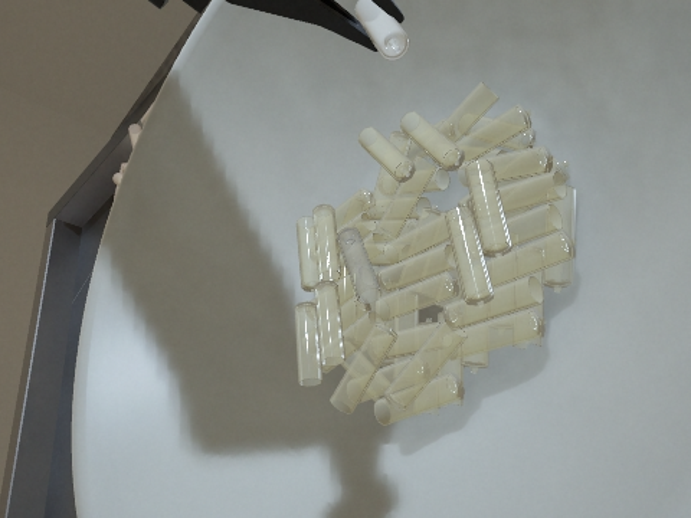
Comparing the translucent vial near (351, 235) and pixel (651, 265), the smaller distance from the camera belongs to pixel (651, 265).
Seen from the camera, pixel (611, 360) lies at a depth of 0.226 meters.
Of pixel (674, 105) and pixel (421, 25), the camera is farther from pixel (421, 25).
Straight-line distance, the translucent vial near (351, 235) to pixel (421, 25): 0.136 meters.
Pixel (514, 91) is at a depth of 0.348 meters.
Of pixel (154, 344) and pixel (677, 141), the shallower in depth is pixel (677, 141).
